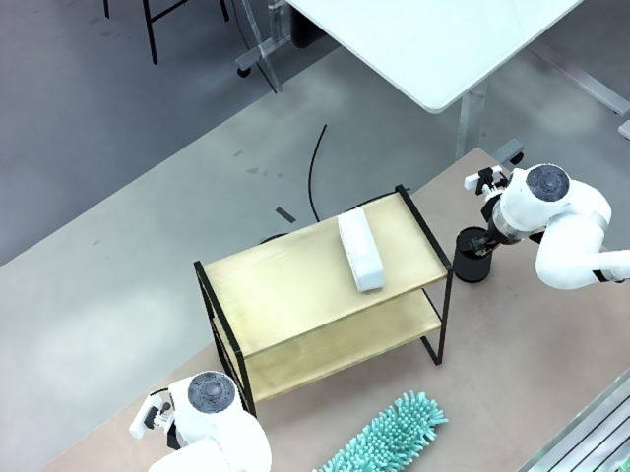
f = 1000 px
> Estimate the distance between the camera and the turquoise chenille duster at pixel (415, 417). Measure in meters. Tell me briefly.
1.91 meters from the camera.
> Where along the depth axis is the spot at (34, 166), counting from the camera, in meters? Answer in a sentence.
It's about 3.47 meters away.
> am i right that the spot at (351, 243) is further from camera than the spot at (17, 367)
No
